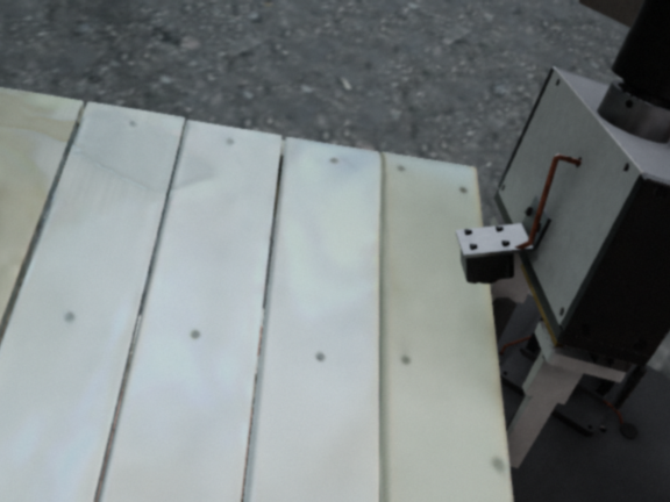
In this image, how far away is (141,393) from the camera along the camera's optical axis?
416 mm

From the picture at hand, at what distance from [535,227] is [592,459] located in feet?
3.29

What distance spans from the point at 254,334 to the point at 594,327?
166 mm

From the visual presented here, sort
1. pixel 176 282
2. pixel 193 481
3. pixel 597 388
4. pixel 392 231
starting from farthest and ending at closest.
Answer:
1. pixel 597 388
2. pixel 392 231
3. pixel 176 282
4. pixel 193 481

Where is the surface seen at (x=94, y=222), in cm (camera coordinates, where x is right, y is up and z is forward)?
(-12.9, 1.5, 48.2)

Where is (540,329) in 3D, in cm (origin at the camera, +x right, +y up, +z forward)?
(9.6, -3.7, 41.9)

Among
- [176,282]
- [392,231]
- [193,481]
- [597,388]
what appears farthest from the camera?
[597,388]

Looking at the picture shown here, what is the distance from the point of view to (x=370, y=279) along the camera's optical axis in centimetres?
49.2

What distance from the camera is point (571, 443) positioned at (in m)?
1.35

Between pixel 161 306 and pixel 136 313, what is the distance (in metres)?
0.01

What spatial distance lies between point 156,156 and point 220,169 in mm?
38

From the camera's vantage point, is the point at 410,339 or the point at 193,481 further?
the point at 410,339

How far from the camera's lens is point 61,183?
497mm

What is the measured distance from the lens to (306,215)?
1.693 feet

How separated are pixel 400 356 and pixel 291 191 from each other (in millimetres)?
127

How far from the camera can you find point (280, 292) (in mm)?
474

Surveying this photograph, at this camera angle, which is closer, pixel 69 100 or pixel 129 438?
pixel 129 438

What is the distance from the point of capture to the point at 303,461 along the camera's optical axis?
408 mm

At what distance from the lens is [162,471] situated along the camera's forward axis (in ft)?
1.28

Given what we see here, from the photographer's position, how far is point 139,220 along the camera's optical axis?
48.9cm

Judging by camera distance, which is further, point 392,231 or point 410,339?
point 392,231

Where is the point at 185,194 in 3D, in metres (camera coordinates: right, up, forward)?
(-0.084, 0.032, 0.508)

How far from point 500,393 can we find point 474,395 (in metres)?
0.01
